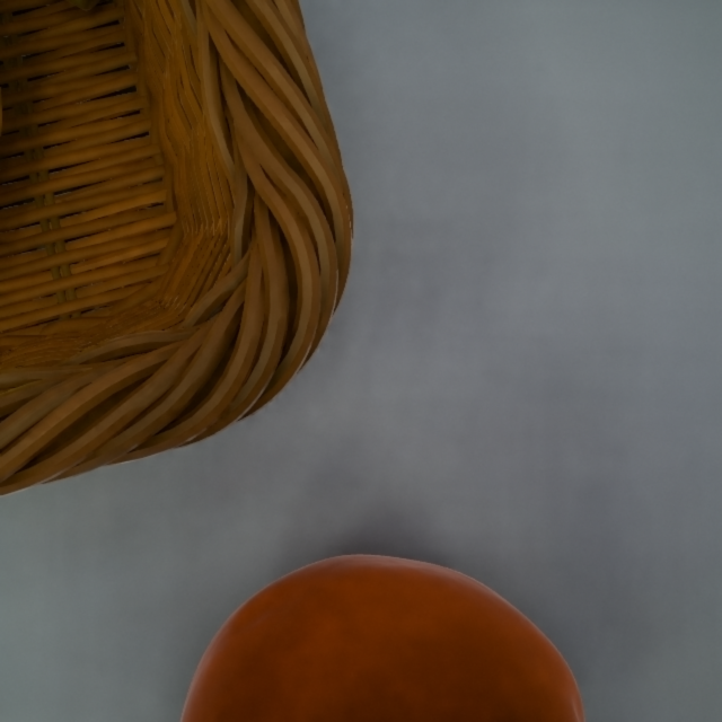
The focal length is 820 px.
Point column 230, row 543 lies at roughly 18.3 cm from the camera.
Relative to the camera, point column 710, row 608 sits at a depth of 18.1 cm.
The distance from the camera to the orange-brown basket at column 76, row 382 is 11.4 cm.
Looking through the camera, point column 432, row 361 is about 18.8 cm away.
